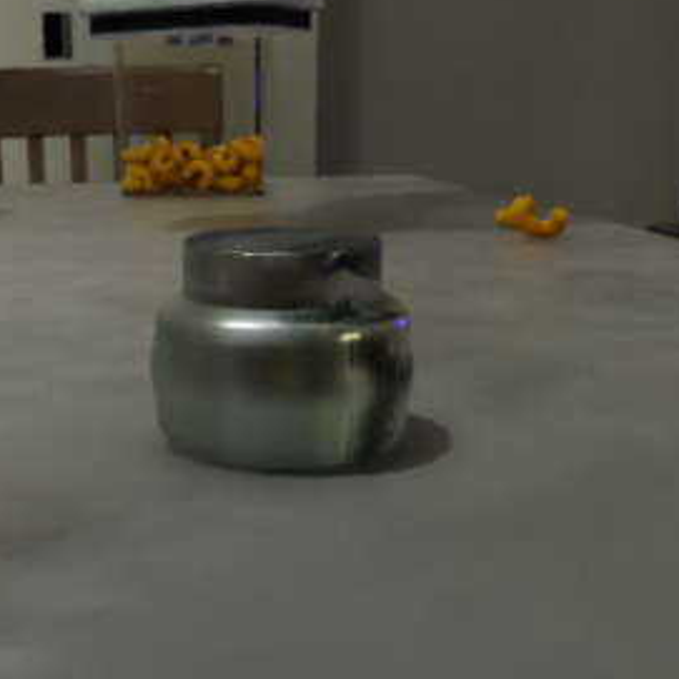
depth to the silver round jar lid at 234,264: 32.8 cm.
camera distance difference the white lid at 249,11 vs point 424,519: 45.4 cm.
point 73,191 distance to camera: 121.5 cm.
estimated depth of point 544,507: 31.0 cm.
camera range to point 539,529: 29.4 cm.
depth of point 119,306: 57.6 cm.
